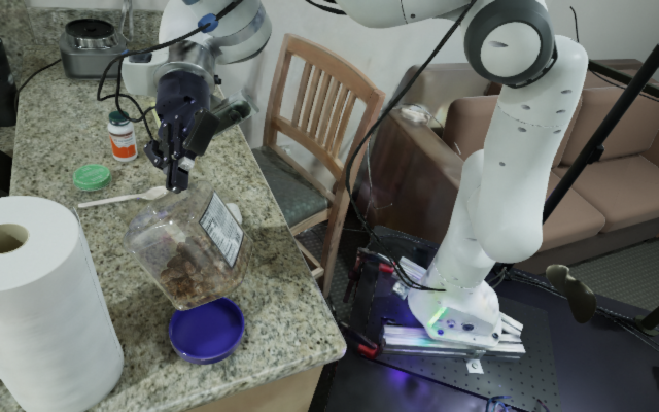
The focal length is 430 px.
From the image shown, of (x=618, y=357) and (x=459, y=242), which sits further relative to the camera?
(x=618, y=357)

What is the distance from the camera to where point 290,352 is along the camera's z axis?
699mm

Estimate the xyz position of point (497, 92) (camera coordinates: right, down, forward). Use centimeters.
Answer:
(80.8, -54.6, 207.0)

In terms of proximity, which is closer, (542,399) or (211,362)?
(211,362)

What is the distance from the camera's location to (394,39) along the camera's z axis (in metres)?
1.807

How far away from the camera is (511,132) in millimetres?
655

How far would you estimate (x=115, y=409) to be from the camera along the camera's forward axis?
1.944ft

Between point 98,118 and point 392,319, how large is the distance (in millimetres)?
872

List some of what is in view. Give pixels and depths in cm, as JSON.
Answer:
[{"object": "white bottle", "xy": [128, 141], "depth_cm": 93.6}, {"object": "container", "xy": [171, 242], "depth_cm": 55.9}, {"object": "wooden chair", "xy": [312, 208], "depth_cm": 149.2}]

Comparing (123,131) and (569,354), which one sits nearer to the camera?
(123,131)

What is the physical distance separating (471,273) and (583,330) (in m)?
0.520

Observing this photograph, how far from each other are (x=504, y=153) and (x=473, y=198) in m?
0.120

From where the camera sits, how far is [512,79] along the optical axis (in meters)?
0.550

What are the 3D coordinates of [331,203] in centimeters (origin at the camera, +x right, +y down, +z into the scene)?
(0.6, -0.9, 155.6)

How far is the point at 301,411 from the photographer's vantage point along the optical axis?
3.024ft

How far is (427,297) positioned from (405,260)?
7.54 inches

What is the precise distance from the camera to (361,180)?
87.65 inches

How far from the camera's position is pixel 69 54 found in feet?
3.673
